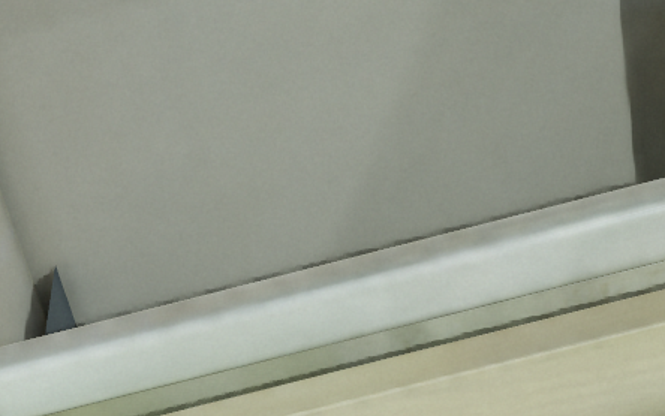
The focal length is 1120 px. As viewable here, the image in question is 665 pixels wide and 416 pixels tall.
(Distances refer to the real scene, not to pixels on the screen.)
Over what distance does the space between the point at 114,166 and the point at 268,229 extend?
0.229 feet

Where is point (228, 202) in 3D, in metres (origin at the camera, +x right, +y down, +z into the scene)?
(-0.043, -0.002, 0.465)

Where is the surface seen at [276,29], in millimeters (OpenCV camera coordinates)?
(-22, -69, 444)

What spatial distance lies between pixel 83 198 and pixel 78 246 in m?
0.021

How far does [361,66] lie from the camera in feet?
1.494

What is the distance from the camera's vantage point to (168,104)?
447mm

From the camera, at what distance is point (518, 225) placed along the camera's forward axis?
34.3 centimetres

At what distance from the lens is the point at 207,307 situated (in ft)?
1.096

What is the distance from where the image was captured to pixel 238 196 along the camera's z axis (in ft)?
1.525

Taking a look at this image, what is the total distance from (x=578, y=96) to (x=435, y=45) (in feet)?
0.211

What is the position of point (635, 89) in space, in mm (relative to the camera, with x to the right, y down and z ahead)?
(121, -47, 478)

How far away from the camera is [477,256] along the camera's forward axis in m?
0.333

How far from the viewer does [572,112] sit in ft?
1.566

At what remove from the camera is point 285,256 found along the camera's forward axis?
1.566 feet

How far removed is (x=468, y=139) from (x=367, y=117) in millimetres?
43

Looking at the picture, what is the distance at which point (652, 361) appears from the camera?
315 mm

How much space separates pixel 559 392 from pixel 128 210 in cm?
21.1
